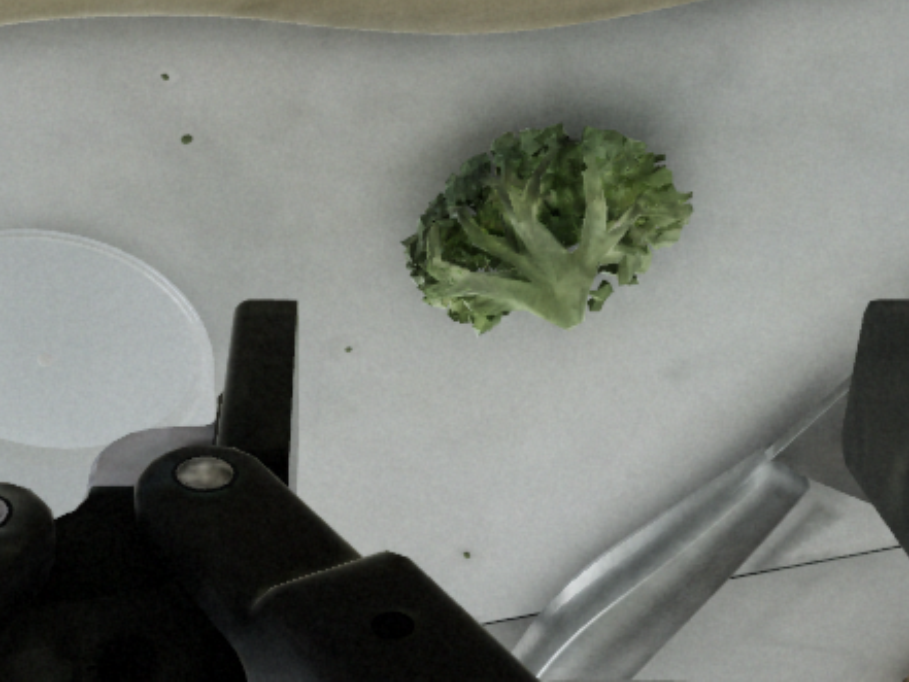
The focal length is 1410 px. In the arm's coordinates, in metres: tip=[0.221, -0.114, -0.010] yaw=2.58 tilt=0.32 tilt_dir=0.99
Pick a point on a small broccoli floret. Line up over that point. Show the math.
Small broccoli floret: at (574, 198)
Where the gripper would land: (521, 92)
Gap right in the picture ≈ 0.007 m
Gap up in the picture ≈ -0.007 m
Picture right, in the arm's axes = (cos(yaw), sin(yaw)) = (cos(2.58), sin(2.58)) = (-0.846, 0.533)
Picture up, in the arm's axes = (-sin(yaw), cos(yaw)) = (-0.533, -0.846)
Move = gap right × picture right + gap up × picture up = 0.007 × (-0.846, 0.533) + (-0.007) × (-0.533, -0.846) = (-0.002, 0.010) m
Goal = tip + move = (0.221, -0.114) + (-0.002, 0.010) = (0.219, -0.104) m
Length of the move = √((-0.002)² + 0.010²) = 0.010 m
Lined up before moving (within 0.02 m)? 0.010 < 0.02, so yes
